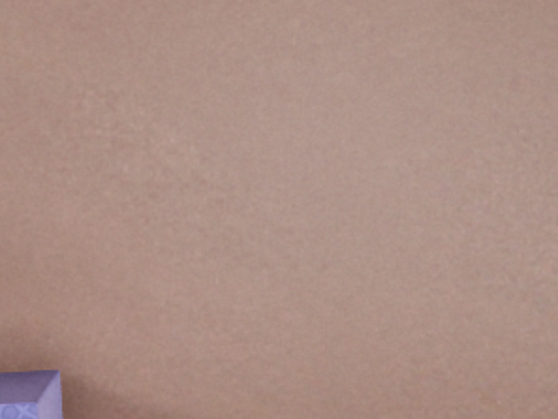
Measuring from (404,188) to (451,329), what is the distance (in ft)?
0.139

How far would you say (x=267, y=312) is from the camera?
32.3cm

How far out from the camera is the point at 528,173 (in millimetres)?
333

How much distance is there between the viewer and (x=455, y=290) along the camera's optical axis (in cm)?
33.0

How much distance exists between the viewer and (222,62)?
32.3 centimetres

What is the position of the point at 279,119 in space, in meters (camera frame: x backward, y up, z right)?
(-0.325, 0.026, 0.000)

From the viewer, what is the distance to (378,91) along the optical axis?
0.328 m

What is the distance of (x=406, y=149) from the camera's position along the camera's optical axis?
329 mm

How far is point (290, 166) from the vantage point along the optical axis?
325mm

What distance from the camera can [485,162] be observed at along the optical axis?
331mm

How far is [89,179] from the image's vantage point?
0.318 m

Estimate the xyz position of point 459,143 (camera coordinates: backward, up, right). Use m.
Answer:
(-0.331, 0.019, 0.051)

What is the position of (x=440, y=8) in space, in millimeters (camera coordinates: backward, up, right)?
(-331, 58, 46)
